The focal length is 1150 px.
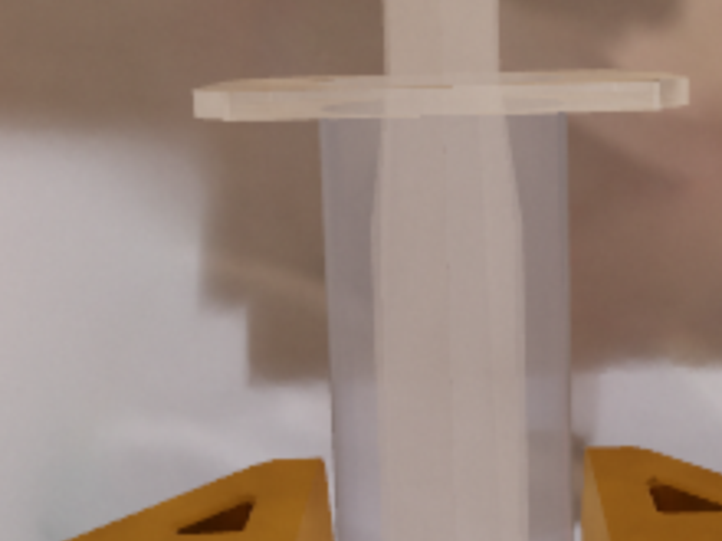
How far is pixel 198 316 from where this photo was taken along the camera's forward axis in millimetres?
144

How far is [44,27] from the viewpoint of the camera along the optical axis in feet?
0.454

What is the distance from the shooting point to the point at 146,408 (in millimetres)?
147

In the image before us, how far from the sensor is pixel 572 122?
136 millimetres

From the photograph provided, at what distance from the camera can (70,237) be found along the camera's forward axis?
14.3cm

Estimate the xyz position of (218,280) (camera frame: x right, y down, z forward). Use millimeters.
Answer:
(-17, 1, 143)

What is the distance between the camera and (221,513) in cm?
8.3

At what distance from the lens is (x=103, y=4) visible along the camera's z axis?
13.7 centimetres

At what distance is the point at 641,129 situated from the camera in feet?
0.445

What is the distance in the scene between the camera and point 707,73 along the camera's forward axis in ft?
0.439
